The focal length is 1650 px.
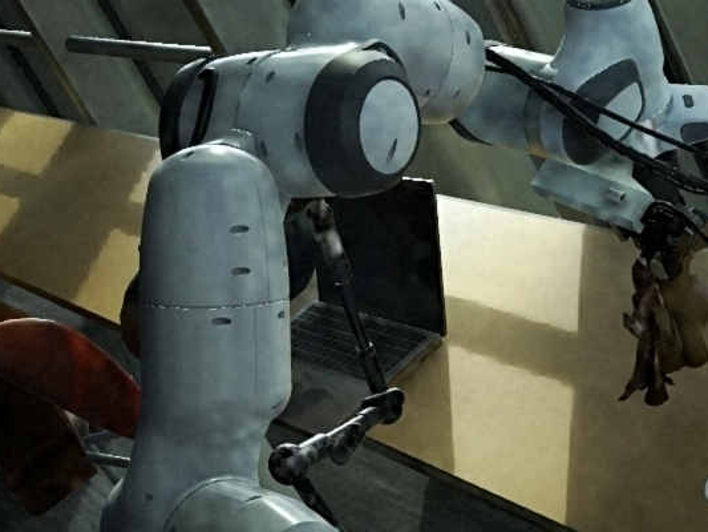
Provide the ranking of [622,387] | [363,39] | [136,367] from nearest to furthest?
[363,39] < [622,387] < [136,367]

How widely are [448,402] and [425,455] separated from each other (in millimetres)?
102

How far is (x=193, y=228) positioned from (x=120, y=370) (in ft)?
6.48

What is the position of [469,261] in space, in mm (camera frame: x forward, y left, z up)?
(2380, -167, 7)

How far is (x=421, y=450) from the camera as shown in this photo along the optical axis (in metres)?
2.02

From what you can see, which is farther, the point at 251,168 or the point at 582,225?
the point at 582,225

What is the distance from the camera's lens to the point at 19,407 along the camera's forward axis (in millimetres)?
3338

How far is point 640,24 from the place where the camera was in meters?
1.54

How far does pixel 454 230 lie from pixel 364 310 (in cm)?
20.8

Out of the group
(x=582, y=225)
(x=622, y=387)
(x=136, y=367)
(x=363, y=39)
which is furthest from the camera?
(x=136, y=367)

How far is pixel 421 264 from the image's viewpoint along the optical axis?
222.8cm

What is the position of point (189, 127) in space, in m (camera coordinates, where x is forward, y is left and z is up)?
(1.247, 0.124, 0.105)

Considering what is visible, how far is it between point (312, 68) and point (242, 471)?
12.16 inches

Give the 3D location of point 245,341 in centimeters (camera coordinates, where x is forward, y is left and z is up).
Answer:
(116.9, 7.7, -5.3)

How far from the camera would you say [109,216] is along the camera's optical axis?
3.27 metres

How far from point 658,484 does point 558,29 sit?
72.2 cm

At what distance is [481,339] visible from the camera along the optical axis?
217.8 centimetres

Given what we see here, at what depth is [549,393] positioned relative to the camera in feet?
6.54

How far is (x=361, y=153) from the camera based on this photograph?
3.857 ft

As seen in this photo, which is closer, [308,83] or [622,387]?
[308,83]

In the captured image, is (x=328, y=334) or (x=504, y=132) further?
(x=328, y=334)

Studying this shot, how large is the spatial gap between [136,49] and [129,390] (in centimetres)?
81.4

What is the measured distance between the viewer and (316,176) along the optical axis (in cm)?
119.5
